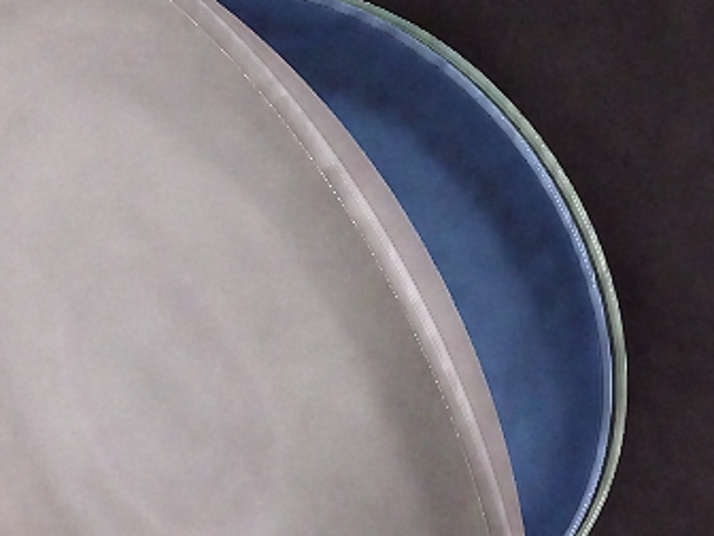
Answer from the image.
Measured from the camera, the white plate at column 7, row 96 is 0.149 m away.
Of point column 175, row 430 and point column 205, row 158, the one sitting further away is point column 175, row 430.
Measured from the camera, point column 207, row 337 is 0.130 m away.
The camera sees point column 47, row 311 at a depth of 0.167 m.
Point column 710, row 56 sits 0.133 m from the camera.
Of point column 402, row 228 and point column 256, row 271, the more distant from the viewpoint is point column 256, row 271.
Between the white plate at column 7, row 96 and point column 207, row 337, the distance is 0.072 m.
